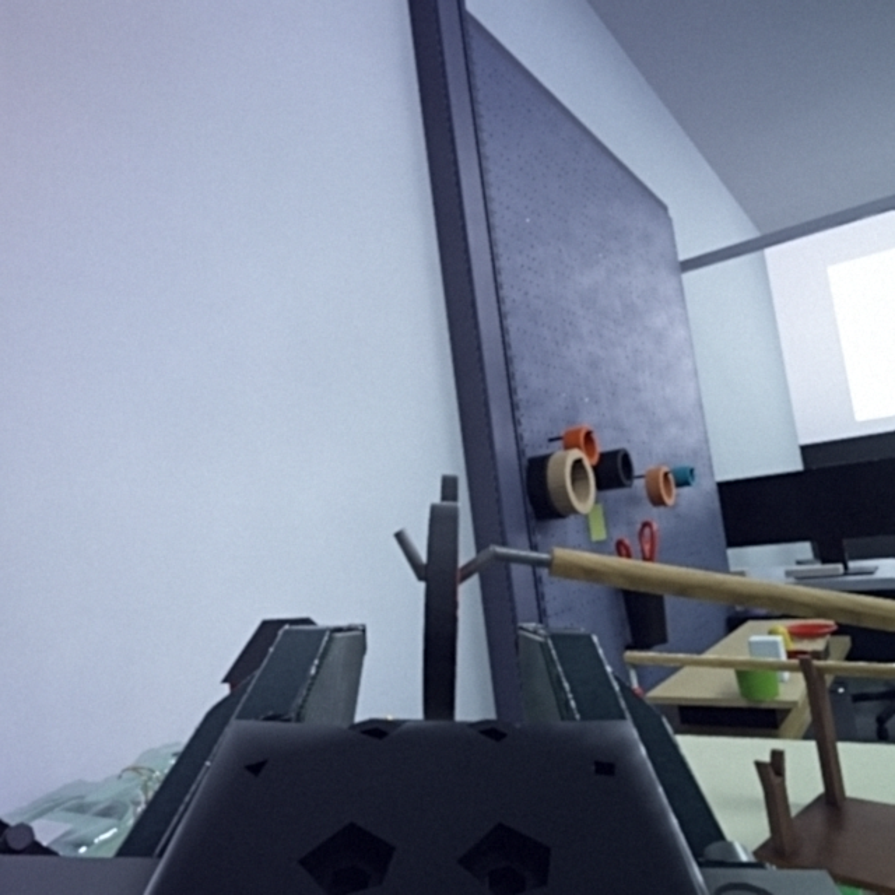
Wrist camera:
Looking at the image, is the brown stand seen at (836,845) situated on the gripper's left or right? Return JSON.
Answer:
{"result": "right"}
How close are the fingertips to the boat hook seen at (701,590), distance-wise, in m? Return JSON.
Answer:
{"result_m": 0.089}
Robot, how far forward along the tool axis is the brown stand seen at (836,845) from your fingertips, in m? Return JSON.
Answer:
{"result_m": 0.240}
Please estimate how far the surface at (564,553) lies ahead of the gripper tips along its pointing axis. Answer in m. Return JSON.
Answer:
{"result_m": 0.058}
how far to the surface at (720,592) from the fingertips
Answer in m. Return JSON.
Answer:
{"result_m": 0.093}
